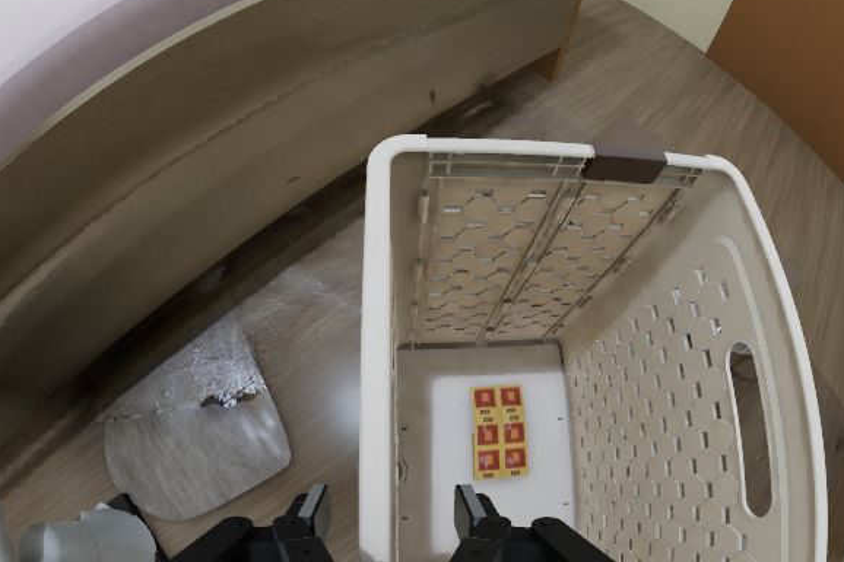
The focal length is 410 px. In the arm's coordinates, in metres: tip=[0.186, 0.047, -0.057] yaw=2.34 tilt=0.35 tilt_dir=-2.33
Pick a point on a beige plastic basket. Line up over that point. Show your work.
Beige plastic basket: pixel (400, 445)
Where the gripper would land: (393, 500)
Gap right in the picture ≈ 0.004 m
Gap up in the picture ≈ 0.043 m
Picture right, in the arm's axes = (cos(yaw), sin(yaw)) = (cos(2.34), sin(2.34)) = (-0.696, 0.718)
Picture up, in the arm's axes = (-sin(yaw), cos(yaw)) = (-0.718, -0.696)
Move = gap right × picture right + gap up × picture up = 0.004 × (-0.696, 0.718) + 0.043 × (-0.718, -0.696) = (-0.034, -0.027) m
New position = tip + move = (0.186, 0.047) + (-0.034, -0.027) = (0.152, 0.020) m
Distance to move = √((-0.034)² + (-0.027)²) = 0.043 m
Lined up before the move (within 0.02 m)? 0.043 ≥ 0.02, so no
